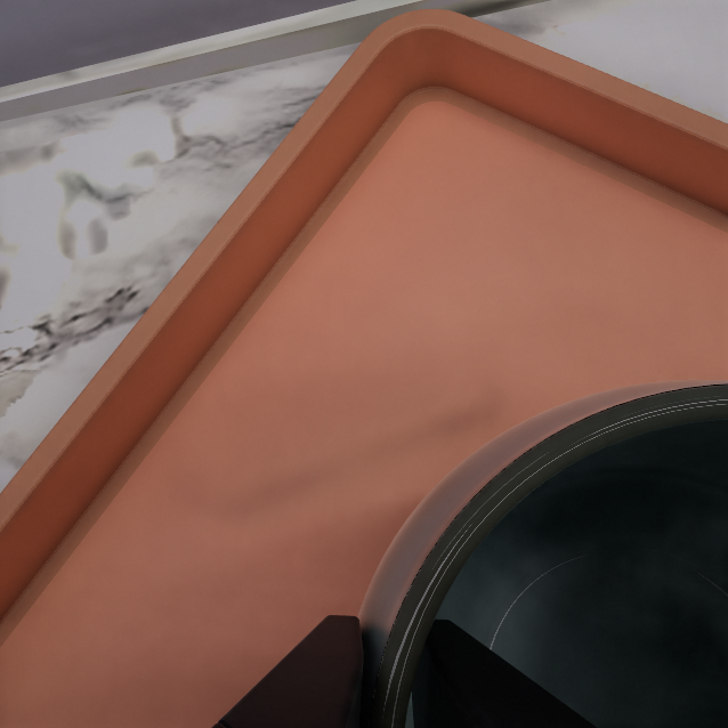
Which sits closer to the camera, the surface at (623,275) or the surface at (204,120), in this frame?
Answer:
The surface at (623,275).
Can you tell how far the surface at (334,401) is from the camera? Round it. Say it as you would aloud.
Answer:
Twenty-one centimetres.
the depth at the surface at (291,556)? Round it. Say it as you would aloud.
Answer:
Twenty centimetres.
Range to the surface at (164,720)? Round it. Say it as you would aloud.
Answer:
Nineteen centimetres.
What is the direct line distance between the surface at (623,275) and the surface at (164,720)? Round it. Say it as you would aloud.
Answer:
Sixteen centimetres.
